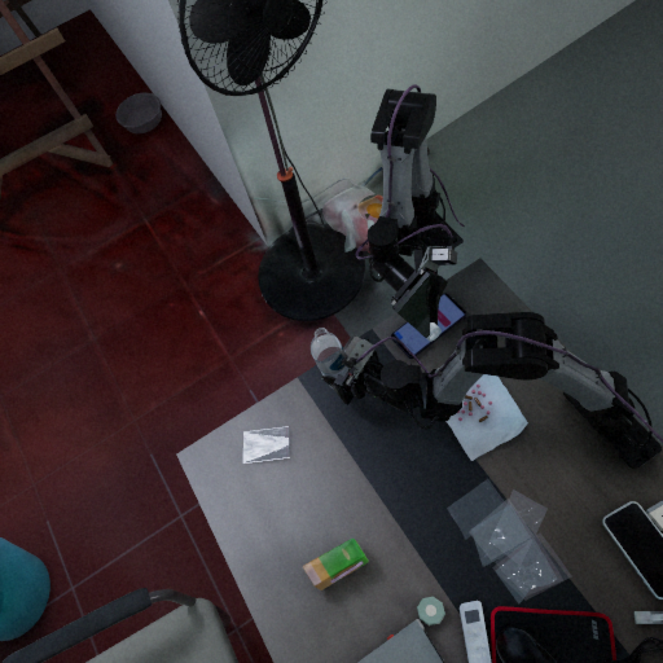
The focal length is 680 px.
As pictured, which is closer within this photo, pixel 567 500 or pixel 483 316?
pixel 483 316

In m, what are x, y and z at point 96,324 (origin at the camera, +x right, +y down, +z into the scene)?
(-0.899, -0.027, 2.604)

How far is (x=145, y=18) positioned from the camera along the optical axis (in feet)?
7.214

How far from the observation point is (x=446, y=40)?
241.8cm

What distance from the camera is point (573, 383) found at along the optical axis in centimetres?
113.1

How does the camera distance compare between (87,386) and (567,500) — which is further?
(87,386)

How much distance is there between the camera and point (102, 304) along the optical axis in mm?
2642

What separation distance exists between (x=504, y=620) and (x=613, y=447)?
38.3cm

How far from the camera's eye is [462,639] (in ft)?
3.948

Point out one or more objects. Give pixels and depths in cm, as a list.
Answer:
- phone (632, 539): 122.3 cm
- empty zip bag (510, 571): 123.5 cm
- white napkin (487, 435): 136.4 cm
- juice box (332, 560): 123.9 cm

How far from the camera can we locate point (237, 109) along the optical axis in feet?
6.837

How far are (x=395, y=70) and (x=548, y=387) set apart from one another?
144.0 centimetres

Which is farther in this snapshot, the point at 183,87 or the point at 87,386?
the point at 87,386

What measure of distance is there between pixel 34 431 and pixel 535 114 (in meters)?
2.261

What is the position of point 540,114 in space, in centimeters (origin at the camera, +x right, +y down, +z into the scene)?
(83.5, -86.6, 271.8)

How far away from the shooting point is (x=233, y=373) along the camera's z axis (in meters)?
2.404

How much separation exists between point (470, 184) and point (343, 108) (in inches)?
23.36

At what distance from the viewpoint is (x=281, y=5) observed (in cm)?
145.4
